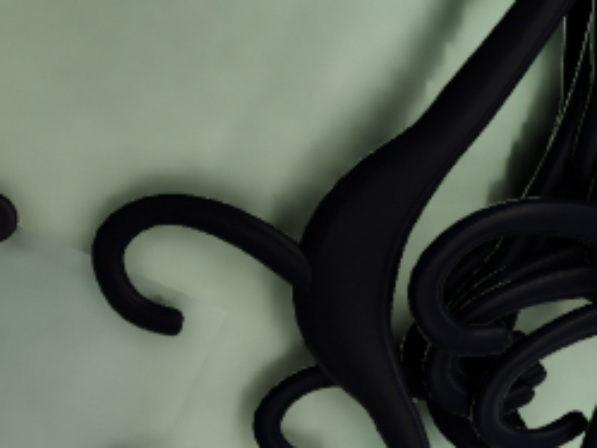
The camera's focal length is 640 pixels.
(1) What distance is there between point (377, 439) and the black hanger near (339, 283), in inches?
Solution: approx. 3.8 inches
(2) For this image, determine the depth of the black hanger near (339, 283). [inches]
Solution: approx. 8.5 inches
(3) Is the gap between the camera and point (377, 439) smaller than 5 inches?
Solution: no
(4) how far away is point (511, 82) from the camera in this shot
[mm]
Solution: approx. 193 millimeters
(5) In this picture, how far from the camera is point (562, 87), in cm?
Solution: approx. 23.1 centimeters
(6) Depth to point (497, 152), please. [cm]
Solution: approx. 23.7 centimeters
